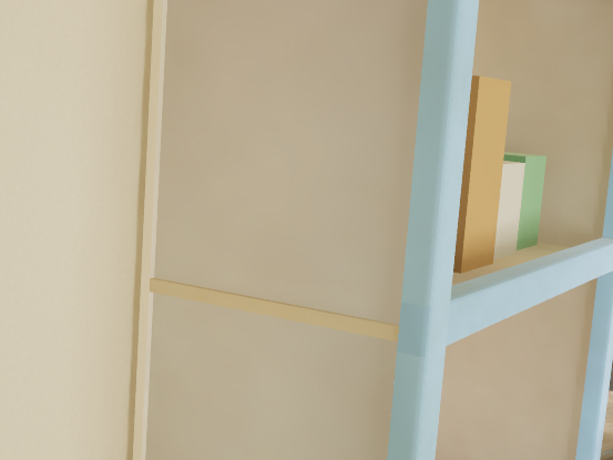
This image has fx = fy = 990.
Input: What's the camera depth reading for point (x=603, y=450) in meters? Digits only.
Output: 1.59
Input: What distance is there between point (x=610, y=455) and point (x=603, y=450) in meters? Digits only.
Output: 0.04
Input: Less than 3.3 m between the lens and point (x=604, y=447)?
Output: Yes.
